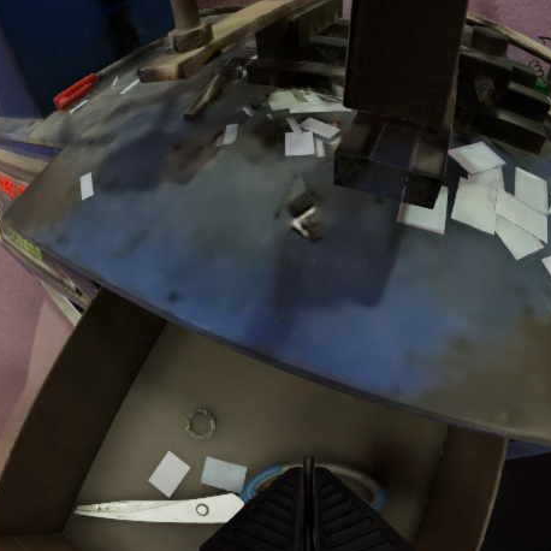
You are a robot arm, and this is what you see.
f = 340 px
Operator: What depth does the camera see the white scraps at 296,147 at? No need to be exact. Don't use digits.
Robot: fourteen centimetres
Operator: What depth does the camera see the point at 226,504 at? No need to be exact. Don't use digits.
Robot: seventeen centimetres
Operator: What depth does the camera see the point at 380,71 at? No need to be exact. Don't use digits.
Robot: six centimetres
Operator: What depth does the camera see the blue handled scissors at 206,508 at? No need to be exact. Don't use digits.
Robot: seventeen centimetres
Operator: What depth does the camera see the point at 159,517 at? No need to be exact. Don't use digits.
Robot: seventeen centimetres
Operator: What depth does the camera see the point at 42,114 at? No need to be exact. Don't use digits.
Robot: twenty centimetres
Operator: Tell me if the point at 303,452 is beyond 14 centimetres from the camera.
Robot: yes
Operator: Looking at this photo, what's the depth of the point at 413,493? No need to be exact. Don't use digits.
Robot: seventeen centimetres
